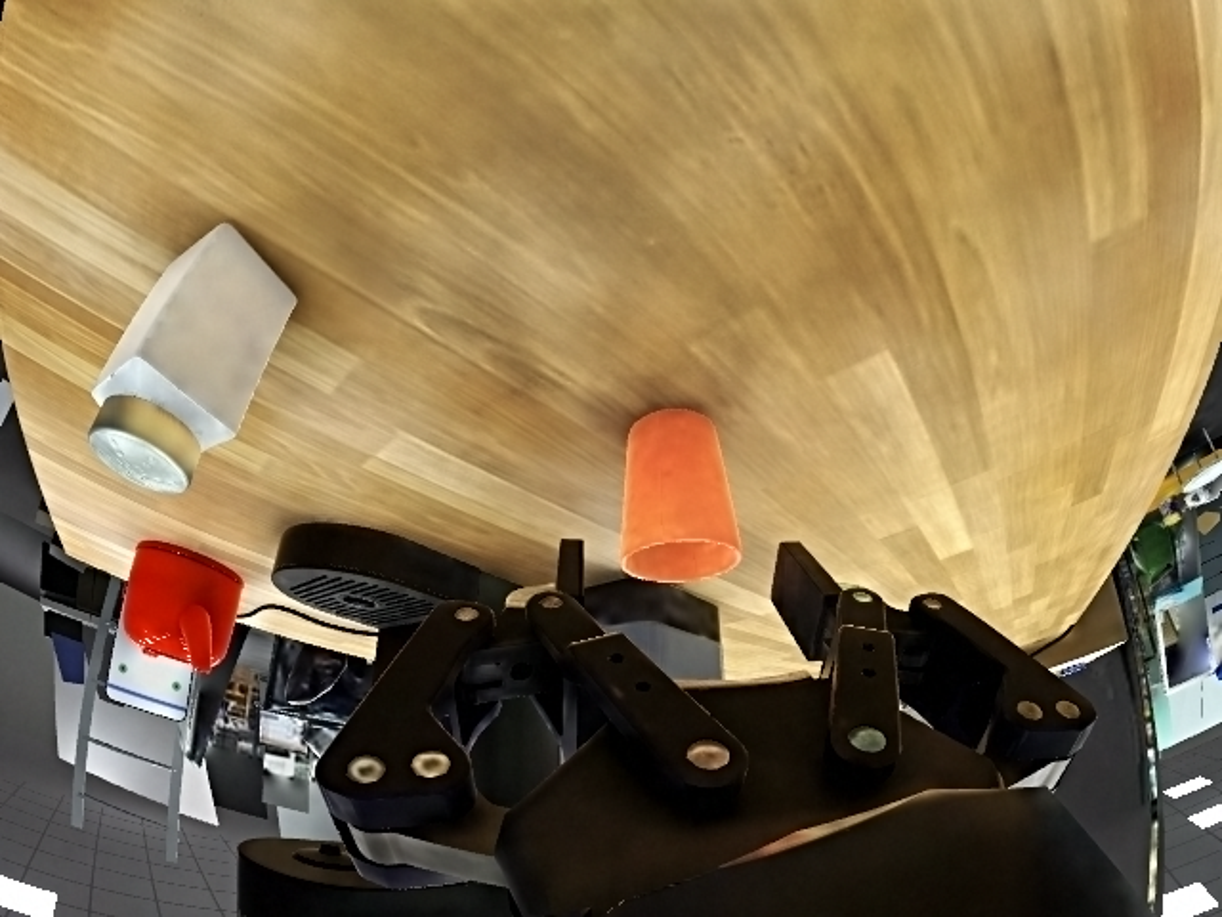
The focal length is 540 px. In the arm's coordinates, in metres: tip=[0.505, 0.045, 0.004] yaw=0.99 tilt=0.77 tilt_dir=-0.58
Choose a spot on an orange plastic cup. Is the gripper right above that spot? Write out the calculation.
Orange plastic cup: pixel (699, 543)
Going straight down, the gripper lands at: (670, 430)
Error right in the image ≈ 0.011 m
Error up in the image ≈ -0.019 m
Image right, in the arm's axes = (cos(yaw), sin(yaw)) = (cos(0.99), sin(0.99)) = (0.549, 0.836)
Image up, in the arm's axes = (-sin(yaw), cos(yaw)) = (-0.836, 0.549)
Move = error right * image right + error up * image up = 0.011 * (0.549, 0.836) + (-0.019) * (-0.836, 0.549) = (0.022, -0.001) m
Target = tip + move = (0.505, 0.045) + (0.022, -0.001) = (0.527, 0.044) m
Length of the move = sqrt(0.022^2 + (-0.001)^2) = 0.022 m
Lined up (within 0.02 m)? 0.022 >= 0.02, so no
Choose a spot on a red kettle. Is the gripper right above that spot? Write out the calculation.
Red kettle: pixel (186, 610)
Going straight down, the gripper lands at: (670, 430)
Error right in the image ≈ -0.337 m
Error up in the image ≈ -0.179 m
Image right, in the arm's axes = (cos(yaw), sin(yaw)) = (cos(0.99), sin(0.99)) = (0.549, 0.836)
Image up, in the arm's axes = (-sin(yaw), cos(yaw)) = (-0.836, 0.549)
Move = error right * image right + error up * image up = -0.337 * (0.549, 0.836) + (-0.179) * (-0.836, 0.549) = (-0.035, -0.380) m
Target = tip + move = (0.505, 0.045) + (-0.035, -0.380) = (0.470, -0.335) m
Length of the move = sqrt((-0.035)^2 + (-0.380)^2) = 0.382 m
Lined up (within 0.02 m)? 0.382 >= 0.02, so no
